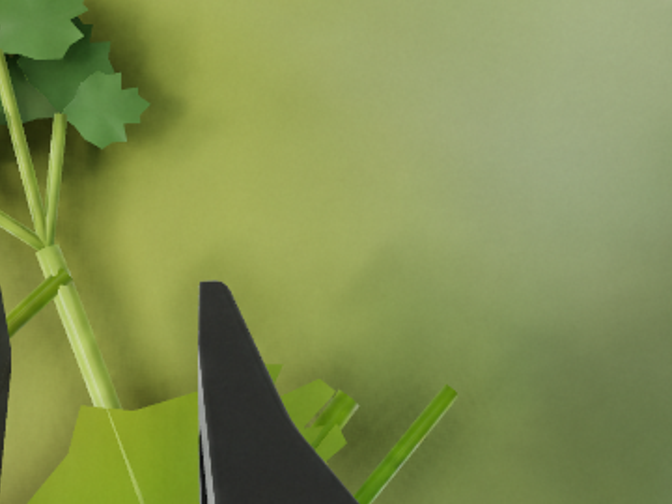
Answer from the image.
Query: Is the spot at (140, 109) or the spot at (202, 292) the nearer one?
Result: the spot at (202, 292)
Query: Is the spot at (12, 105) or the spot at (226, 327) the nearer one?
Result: the spot at (226, 327)
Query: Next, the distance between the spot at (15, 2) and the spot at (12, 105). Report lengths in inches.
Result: about 0.6 inches
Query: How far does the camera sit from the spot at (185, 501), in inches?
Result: about 6.2 inches
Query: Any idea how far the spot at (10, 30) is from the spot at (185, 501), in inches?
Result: about 3.0 inches
